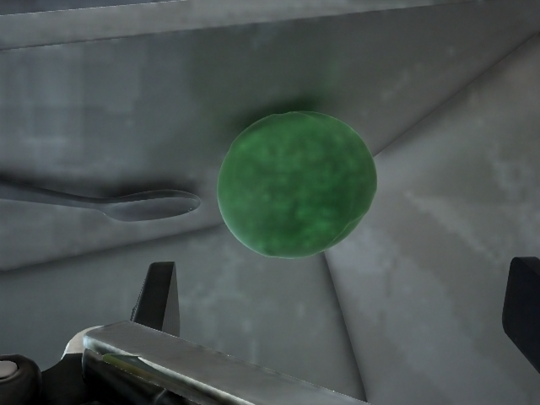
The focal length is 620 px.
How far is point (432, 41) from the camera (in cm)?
21.4
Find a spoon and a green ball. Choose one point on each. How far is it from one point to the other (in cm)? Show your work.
Spoon: at (15, 191), depth ≈ 23.4 cm
Green ball: at (291, 159), depth ≈ 21.7 cm
Offset in the image plane ≈ 10.5 cm
Depth offset = 23.4 - 21.7 = 1.7 cm
Distance = √(offset in the image plane² + depth offset²) = √(10.5² + 1.7²) = 10.6 cm
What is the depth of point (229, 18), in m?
0.164
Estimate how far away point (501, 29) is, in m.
0.220
